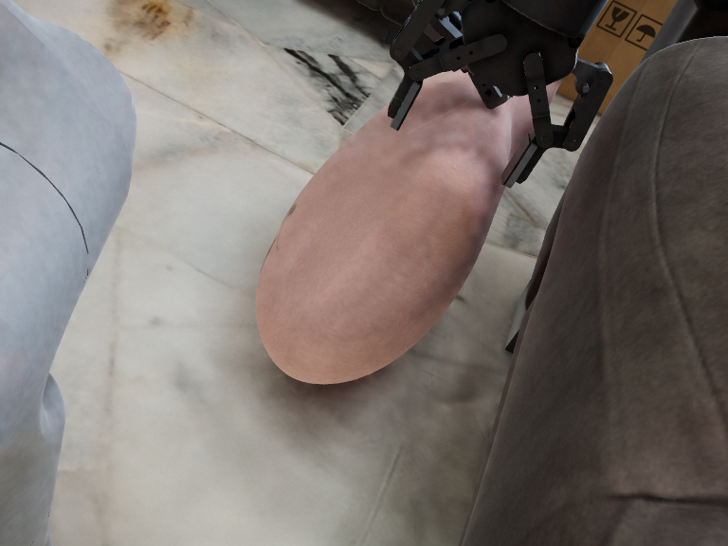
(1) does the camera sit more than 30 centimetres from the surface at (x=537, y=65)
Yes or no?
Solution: yes
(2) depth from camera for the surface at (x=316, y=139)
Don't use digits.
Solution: one hundred fourteen centimetres
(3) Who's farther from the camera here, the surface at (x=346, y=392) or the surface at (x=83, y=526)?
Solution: the surface at (x=346, y=392)
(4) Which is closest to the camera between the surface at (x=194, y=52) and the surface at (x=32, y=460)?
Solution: the surface at (x=32, y=460)
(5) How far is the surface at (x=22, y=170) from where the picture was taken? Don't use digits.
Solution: twenty-nine centimetres
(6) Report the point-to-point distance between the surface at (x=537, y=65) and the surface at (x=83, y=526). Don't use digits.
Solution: forty-eight centimetres
